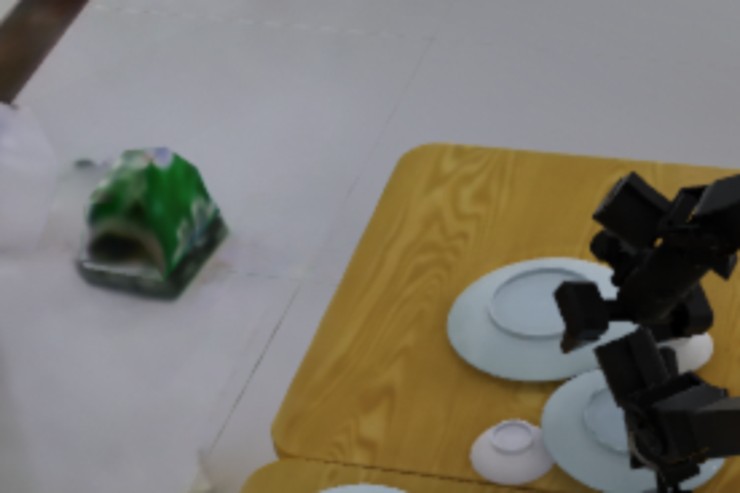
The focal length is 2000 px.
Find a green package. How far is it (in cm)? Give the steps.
Location: (148, 194)
Endpoints: (105, 270), (187, 160)
Size in pixels = sqrt((187 - 105)^2 + (270 - 160)^2) = 137 px
Physical size: about 24.7 cm
Distance from the camera = focal length * physical size / size in pixels = 2000 * 24.7 / 137 = 360.6 cm
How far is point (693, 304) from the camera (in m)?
2.17
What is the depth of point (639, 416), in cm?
182.1
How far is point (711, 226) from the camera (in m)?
1.99
